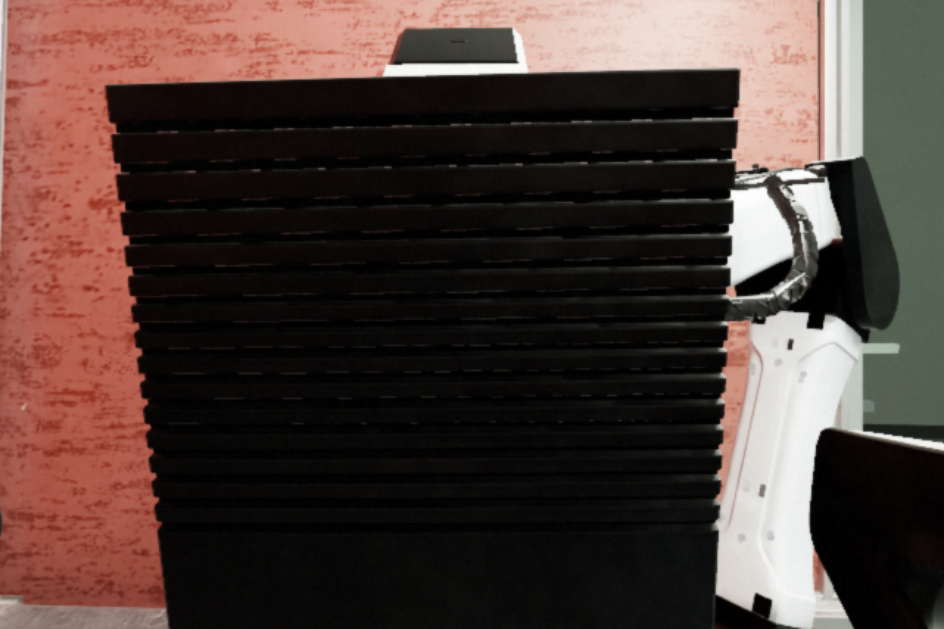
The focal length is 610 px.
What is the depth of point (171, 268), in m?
0.069
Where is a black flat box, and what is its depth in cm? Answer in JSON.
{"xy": [499, 379], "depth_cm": 6.9}
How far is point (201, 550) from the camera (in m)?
0.073
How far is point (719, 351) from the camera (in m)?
0.068
